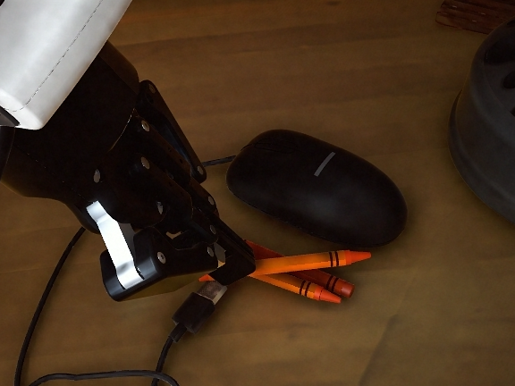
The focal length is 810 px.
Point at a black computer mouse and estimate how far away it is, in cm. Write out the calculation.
Position in the image: (274, 183)
Endpoints: (238, 152), (404, 226)
Size in pixels = √((404 - 238)² + (226 - 152)²) = 182 px
Physical size ≈ 10.4 cm
Distance from the camera = focal length · physical size / size in pixels = 810 · 10.4 / 182 = 46.3 cm
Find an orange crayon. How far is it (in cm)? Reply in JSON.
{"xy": [299, 264], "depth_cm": 42.4}
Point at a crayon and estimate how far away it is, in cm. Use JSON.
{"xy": [316, 290], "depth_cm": 42.7}
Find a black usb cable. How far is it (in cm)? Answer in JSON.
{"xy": [206, 304], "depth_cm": 41.9}
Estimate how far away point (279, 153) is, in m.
0.467
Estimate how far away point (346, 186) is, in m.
0.447
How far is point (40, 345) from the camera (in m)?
0.423
